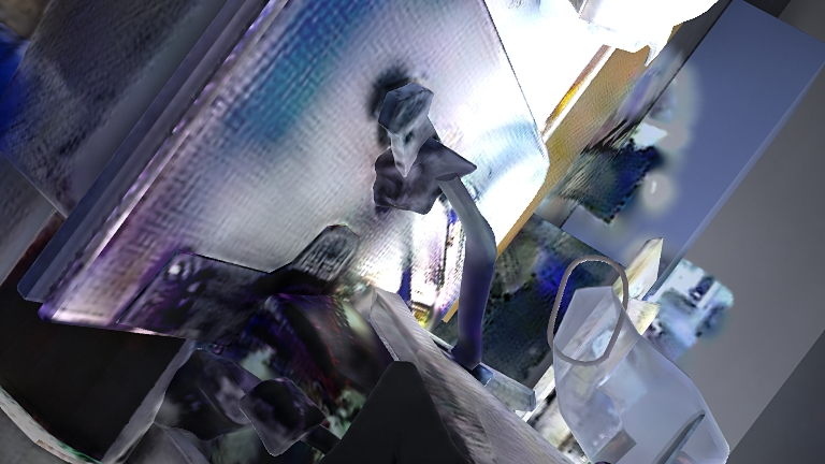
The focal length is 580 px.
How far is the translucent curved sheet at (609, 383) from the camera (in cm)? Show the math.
Real span ≈ 9.4 cm
Edges: (559, 412), (663, 353)
Span in pixels = sqrt((663 - 559)^2 + (412 - 353)^2) = 120 px
Depth = focal length * real span / span in pixels = 580 * 9.4 / 120 = 45.4 cm
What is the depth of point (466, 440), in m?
0.142
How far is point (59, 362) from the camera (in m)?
0.167
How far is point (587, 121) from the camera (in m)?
1.535
